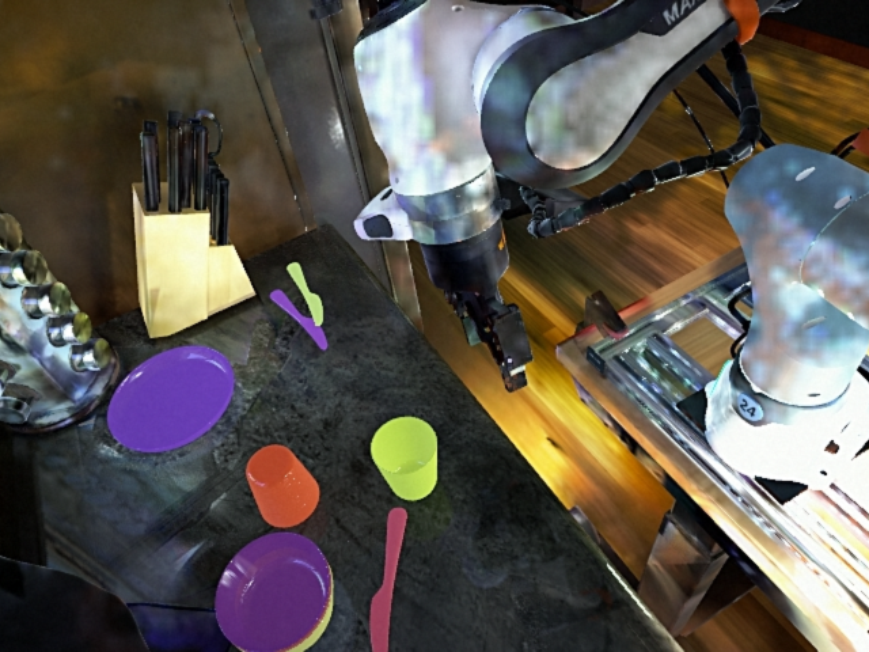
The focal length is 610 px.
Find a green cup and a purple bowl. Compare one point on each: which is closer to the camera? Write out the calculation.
Green cup: pixel (397, 442), depth ≈ 74.7 cm
Purple bowl: pixel (254, 587), depth ≈ 67.7 cm
Depths: 67.7 < 74.7
Closer: purple bowl
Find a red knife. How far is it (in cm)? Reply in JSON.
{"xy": [391, 560], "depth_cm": 68.8}
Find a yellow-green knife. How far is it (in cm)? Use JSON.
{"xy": [295, 269], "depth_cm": 106.4}
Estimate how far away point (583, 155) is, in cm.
38.3
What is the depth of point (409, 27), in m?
0.422
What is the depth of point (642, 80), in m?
0.369
